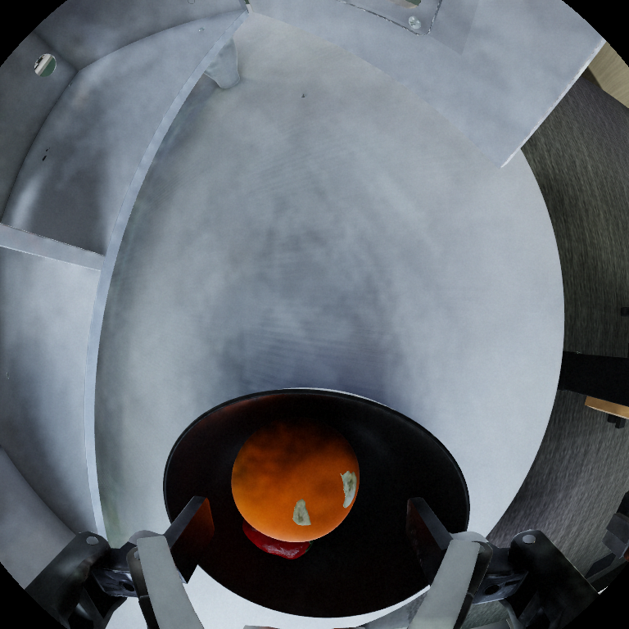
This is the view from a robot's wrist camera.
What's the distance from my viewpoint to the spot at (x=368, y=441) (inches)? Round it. Approximately 7 in
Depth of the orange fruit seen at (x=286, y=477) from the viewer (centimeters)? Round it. Approximately 11 cm
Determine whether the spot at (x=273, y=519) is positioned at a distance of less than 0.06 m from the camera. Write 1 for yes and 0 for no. 0
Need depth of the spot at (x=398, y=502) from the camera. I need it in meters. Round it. Approximately 0.16 m
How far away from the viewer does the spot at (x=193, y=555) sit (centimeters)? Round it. Approximately 7 cm
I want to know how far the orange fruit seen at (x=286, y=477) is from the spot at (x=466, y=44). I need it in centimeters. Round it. Approximately 21 cm
